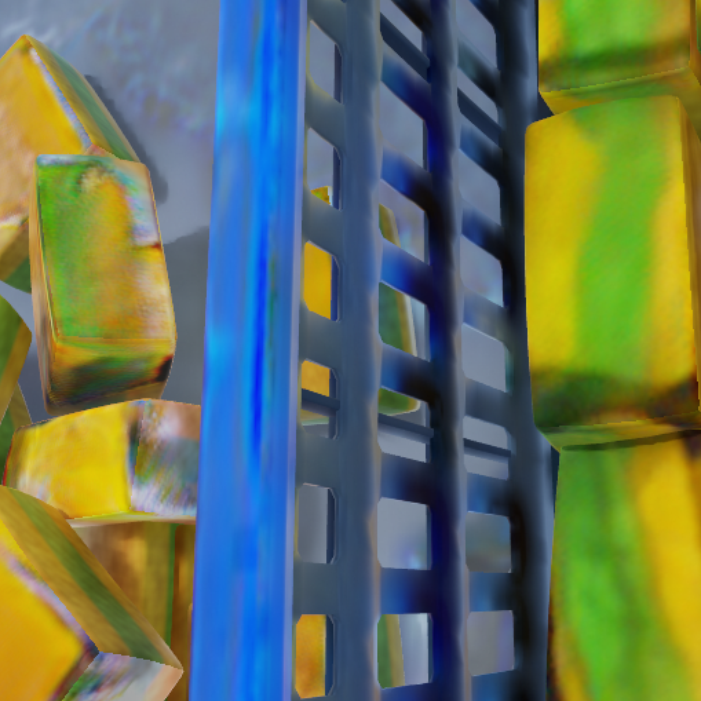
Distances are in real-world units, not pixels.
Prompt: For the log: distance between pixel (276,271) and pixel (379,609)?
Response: 0.073 m

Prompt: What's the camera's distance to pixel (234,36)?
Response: 0.245 m

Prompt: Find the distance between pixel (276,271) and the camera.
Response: 0.228 m

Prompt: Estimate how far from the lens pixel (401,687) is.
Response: 0.248 m

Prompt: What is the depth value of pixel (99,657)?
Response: 0.283 m

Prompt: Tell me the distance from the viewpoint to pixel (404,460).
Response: 0.262 m

